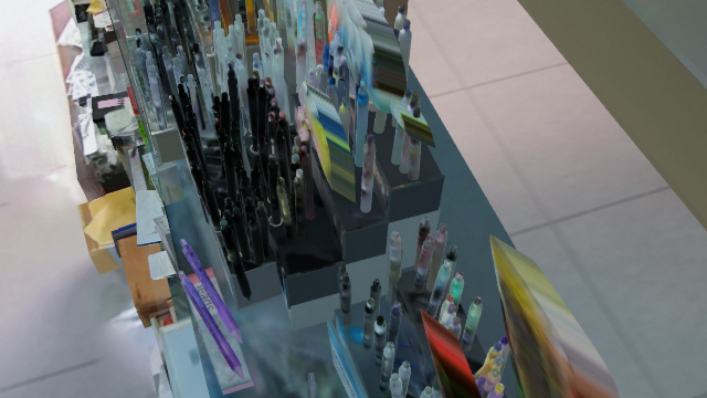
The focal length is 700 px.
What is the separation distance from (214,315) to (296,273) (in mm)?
135

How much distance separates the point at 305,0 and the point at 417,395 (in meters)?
0.376

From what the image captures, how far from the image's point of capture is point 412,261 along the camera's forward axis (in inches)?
28.26

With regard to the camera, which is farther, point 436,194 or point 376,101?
point 436,194

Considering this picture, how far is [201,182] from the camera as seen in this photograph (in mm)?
684

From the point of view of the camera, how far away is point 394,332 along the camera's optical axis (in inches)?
24.89

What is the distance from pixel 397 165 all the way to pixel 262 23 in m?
0.212

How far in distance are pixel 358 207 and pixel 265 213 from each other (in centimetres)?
8.6

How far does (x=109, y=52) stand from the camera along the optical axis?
1.432 m

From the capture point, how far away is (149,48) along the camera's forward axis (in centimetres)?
78.3

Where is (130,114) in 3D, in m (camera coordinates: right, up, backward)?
(-0.412, 0.156, -1.296)

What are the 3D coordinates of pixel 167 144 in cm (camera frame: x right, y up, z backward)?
(-22.3, 6.6, -84.0)

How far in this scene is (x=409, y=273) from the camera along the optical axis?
2.217 ft

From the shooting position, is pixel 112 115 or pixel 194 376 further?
pixel 112 115

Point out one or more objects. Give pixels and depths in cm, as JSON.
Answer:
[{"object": "striped slanted panel", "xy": [328, 138], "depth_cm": 59.7}, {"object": "black pen", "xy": [248, 264], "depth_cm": 70.2}, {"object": "pencil lead box", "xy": [223, 377], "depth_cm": 69.0}, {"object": "purple pen", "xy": [231, 327], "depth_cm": 71.2}]

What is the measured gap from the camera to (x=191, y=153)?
27.10 inches

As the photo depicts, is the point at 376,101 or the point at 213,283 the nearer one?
the point at 376,101

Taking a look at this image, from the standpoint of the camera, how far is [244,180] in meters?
0.653
